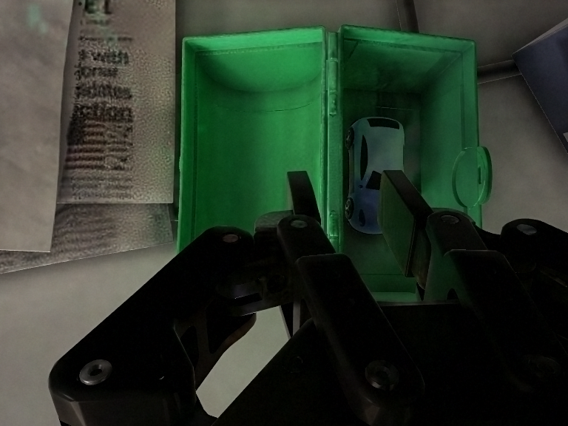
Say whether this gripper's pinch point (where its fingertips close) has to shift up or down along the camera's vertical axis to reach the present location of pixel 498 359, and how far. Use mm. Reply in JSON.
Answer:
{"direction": "down", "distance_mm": 30}

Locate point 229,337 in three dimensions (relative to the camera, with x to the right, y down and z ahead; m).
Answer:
(-0.014, 0.031, 0.118)

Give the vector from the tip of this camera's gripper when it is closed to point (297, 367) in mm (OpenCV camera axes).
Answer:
(-19, 33, -89)

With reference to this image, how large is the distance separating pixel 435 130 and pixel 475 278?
196mm

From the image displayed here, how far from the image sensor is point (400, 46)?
24.7cm

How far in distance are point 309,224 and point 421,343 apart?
4.5 centimetres

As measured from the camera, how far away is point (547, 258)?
0.114 metres

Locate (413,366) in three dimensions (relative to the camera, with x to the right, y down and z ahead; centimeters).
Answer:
(2.0, 2.4, 7.4)

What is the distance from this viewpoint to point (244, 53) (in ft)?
0.824

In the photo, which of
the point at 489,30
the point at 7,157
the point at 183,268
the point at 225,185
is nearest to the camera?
the point at 183,268

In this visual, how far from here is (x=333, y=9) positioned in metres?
0.295

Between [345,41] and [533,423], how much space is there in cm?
20.9

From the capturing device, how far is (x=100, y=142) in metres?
0.245

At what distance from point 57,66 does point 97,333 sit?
19.6cm

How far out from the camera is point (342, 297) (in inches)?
3.52

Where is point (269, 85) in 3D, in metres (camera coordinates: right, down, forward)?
(-0.008, -0.073, 0.268)

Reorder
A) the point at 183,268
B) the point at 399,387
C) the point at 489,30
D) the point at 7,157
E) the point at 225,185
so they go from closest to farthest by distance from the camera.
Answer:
the point at 399,387 < the point at 183,268 < the point at 7,157 < the point at 225,185 < the point at 489,30

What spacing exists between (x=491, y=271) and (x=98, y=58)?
0.227 m

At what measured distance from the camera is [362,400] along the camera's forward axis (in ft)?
0.230

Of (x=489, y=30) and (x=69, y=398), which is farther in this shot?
(x=489, y=30)

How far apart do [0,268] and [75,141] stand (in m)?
0.073

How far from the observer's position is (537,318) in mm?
84

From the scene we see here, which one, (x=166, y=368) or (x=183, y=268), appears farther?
(x=183, y=268)

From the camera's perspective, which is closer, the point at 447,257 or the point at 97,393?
the point at 97,393

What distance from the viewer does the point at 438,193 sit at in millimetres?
269

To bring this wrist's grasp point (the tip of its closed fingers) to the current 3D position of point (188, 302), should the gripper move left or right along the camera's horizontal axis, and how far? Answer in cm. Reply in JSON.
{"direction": "left", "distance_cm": 4.1}

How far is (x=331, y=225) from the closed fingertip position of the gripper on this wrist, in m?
0.049
